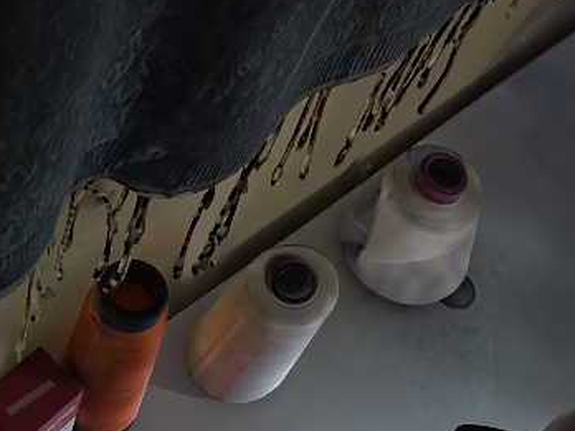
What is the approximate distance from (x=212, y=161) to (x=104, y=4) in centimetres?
14.1

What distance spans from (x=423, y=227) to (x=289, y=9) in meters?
0.320

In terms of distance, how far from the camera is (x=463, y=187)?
728mm

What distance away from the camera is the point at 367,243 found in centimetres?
76.2

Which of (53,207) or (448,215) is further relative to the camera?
(448,215)

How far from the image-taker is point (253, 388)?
27.77 inches

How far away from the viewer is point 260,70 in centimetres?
44.4

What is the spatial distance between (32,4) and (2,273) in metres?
0.121

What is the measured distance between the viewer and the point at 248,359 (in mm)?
672

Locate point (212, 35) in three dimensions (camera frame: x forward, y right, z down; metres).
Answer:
(0.414, -0.023, -0.055)

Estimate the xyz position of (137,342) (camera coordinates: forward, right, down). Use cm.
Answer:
(60.6, -6.7, 5.7)

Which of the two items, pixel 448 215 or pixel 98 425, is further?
pixel 448 215

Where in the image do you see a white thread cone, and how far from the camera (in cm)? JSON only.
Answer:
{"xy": [270, 336], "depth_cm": 64.9}

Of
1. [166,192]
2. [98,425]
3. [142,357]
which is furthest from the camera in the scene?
[98,425]

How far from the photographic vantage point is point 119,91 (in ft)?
1.410

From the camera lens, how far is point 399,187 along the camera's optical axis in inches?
28.74

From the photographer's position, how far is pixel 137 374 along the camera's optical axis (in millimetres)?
634

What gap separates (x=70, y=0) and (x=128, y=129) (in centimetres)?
13.4
